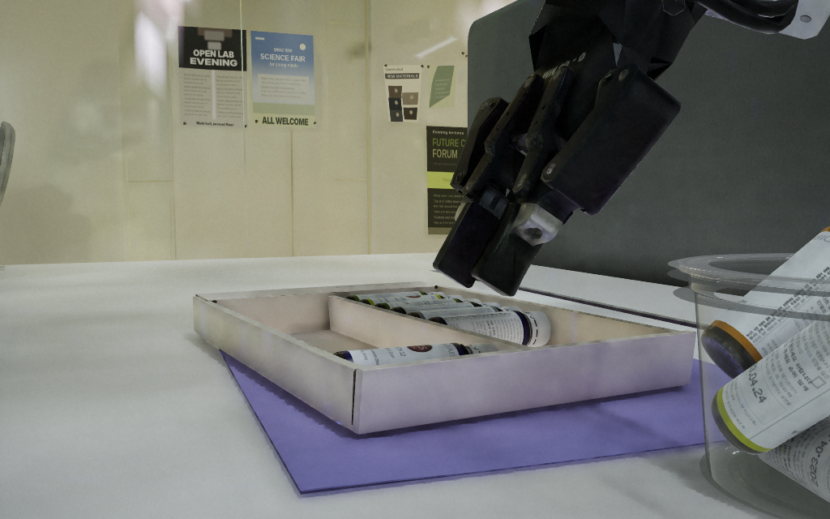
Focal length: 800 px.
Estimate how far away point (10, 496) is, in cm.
25.6
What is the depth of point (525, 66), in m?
1.215
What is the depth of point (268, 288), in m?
0.857
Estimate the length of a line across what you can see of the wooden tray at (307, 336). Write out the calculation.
Physical size ≈ 22.6 cm
Edges: (246, 365), (695, 340)
Size in pixels = √((695 − 246)² + (365 − 340)²) = 450 px
